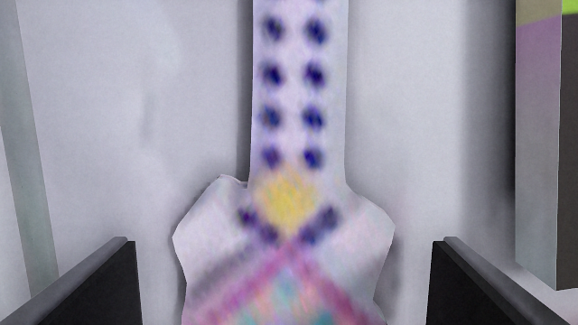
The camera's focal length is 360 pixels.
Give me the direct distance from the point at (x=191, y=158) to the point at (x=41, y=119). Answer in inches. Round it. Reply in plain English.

Taking depth into account, the point at (x=191, y=158) and the point at (x=41, y=119) are 2 inches apart.

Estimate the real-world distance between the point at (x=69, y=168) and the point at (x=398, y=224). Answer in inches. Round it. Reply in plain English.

The point at (x=398, y=224) lies at a distance from the point at (x=69, y=168) of about 4 inches.

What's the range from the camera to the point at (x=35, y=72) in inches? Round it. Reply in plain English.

The distance from the camera to the point at (x=35, y=72) is 4 inches.

